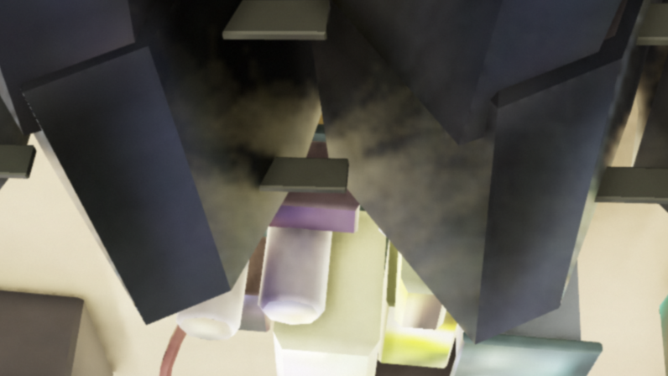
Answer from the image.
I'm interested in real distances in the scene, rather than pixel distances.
<question>How far off is the spot at pixel (537, 337) from the spot at pixel (482, 217)? Answer in a sentence.</question>
<answer>The straight-line distance between the spot at pixel (482, 217) and the spot at pixel (537, 337) is 54 mm.</answer>
<question>The spot at pixel (660, 75) is how far from the spot at pixel (404, 142)? Answer in a sentence.</question>
<answer>The actual distance between the spot at pixel (404, 142) and the spot at pixel (660, 75) is close to 26 mm.</answer>
<question>Range to the spot at pixel (537, 337)? Answer in a sentence.</question>
<answer>The range from the camera to the spot at pixel (537, 337) is 126 mm.</answer>
<question>how about the spot at pixel (660, 75), is it farther than 220 mm from the camera
(yes/no)</question>
<answer>No</answer>
<question>Compute the depth of the spot at pixel (404, 142) in camera coordinates. Use a full sentence.</question>
<answer>The distance from the camera to the spot at pixel (404, 142) comes out to 83 mm.</answer>
<question>Give me the depth of the spot at pixel (482, 217). Answer in a sentence.</question>
<answer>The distance from the camera to the spot at pixel (482, 217) is 77 mm.</answer>
<question>depth of the spot at pixel (580, 262)
Answer in a sentence.</question>
<answer>The range from the camera to the spot at pixel (580, 262) is 174 mm.</answer>
<question>Could you work out the distance between the spot at pixel (580, 262) and the spot at pixel (541, 242)? Answer in a sentence.</question>
<answer>Going straight from the spot at pixel (580, 262) to the spot at pixel (541, 242) covers 95 mm.</answer>
